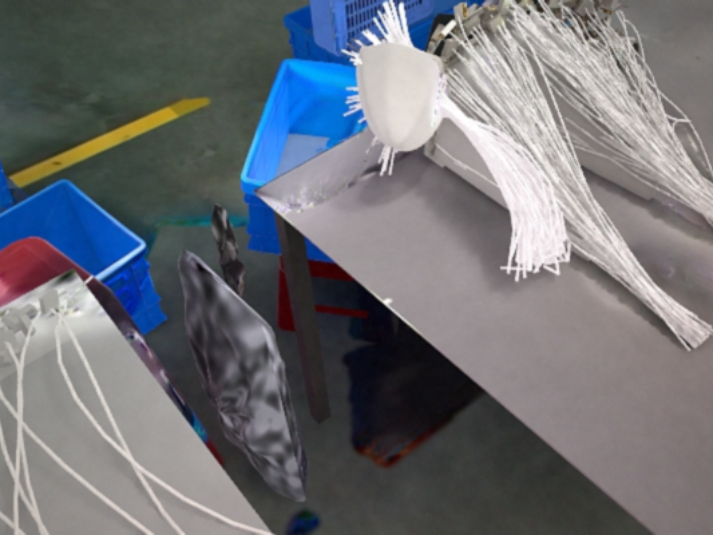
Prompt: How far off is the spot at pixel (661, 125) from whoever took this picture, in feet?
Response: The estimated depth of the spot at pixel (661, 125) from the camera is 4.5 feet.

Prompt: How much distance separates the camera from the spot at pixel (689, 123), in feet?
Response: Measured from the camera, the spot at pixel (689, 123) is 4.7 feet away.

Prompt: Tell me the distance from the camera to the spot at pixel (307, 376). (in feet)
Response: By my estimate, the spot at pixel (307, 376) is 5.8 feet from the camera.

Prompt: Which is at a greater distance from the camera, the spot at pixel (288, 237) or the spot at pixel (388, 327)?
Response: Ranking the spot at pixel (288, 237) and the spot at pixel (388, 327) by depth, the farther comes out as the spot at pixel (388, 327).

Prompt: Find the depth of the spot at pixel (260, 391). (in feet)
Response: Looking through the camera, the spot at pixel (260, 391) is about 4.5 feet away.

